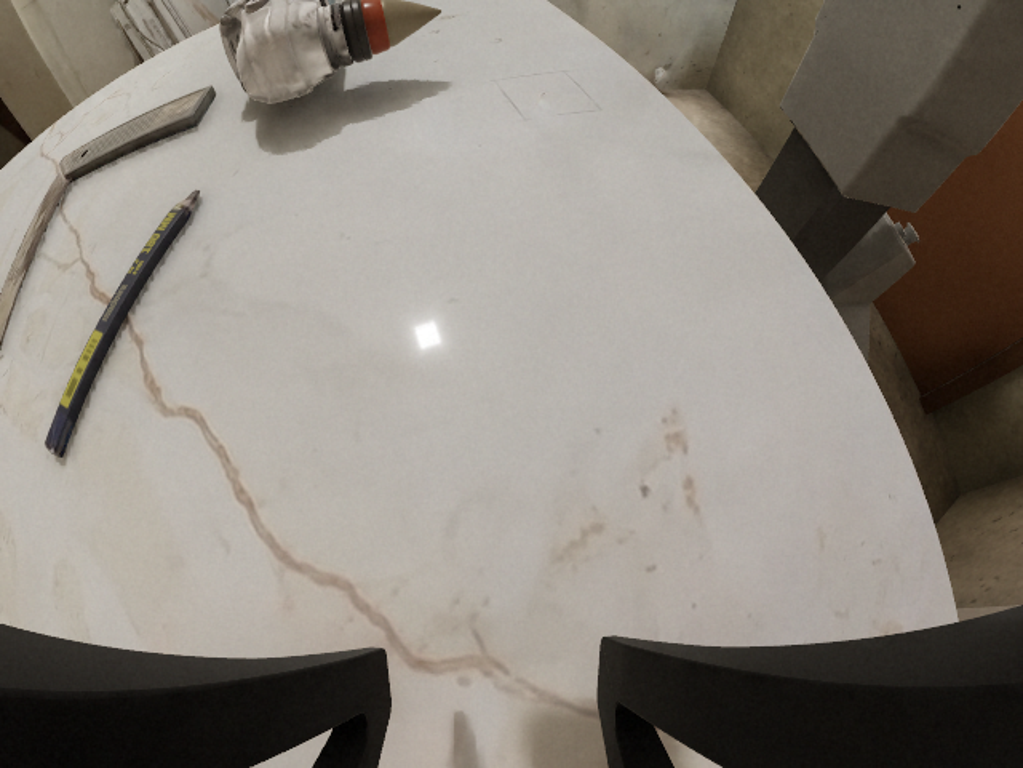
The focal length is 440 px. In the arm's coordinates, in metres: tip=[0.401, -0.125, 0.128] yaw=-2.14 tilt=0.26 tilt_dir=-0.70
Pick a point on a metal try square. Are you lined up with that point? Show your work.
Metal try square: at (117, 146)
Going straight down, the gripper lands at: (494, 628)
Gap right in the picture ≈ -0.274 m
Gap up in the picture ≈ 0.251 m
Picture right, in the arm's axes = (cos(yaw), sin(yaw)) = (cos(-2.14), sin(-2.14)) = (-0.539, -0.842)
Picture up, in the arm's axes = (-sin(yaw), cos(yaw)) = (0.842, -0.539)
Move = gap right × picture right + gap up × picture up = -0.274 × (-0.539, -0.842) + 0.251 × (0.842, -0.539) = (0.359, 0.095) m
Goal = tip + move = (0.401, -0.125) + (0.359, 0.095) = (0.760, -0.030) m
Length of the move = √(0.359² + 0.095²) = 0.371 m
Lined up (within 0.02 m)? 0.371 ≥ 0.02, so no
